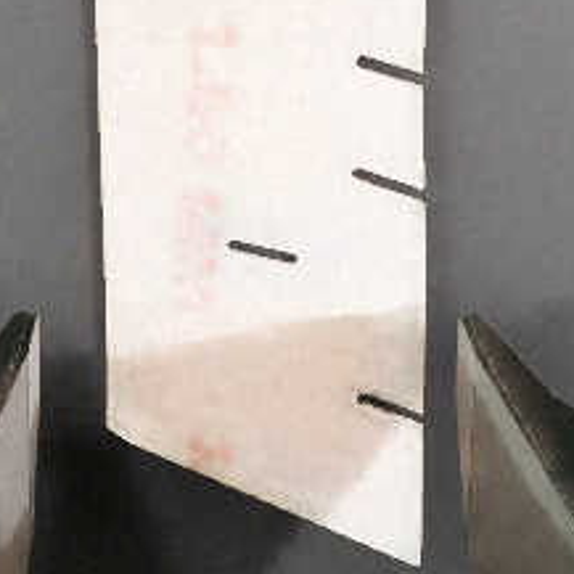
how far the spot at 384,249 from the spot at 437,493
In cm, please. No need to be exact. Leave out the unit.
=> 4
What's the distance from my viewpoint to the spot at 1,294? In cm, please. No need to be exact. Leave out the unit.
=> 20
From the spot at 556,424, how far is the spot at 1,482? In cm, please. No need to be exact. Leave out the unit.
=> 6
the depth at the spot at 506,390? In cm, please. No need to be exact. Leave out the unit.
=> 17
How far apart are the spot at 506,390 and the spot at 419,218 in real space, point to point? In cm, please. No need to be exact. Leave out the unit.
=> 3
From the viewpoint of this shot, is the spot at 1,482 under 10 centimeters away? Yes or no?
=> no
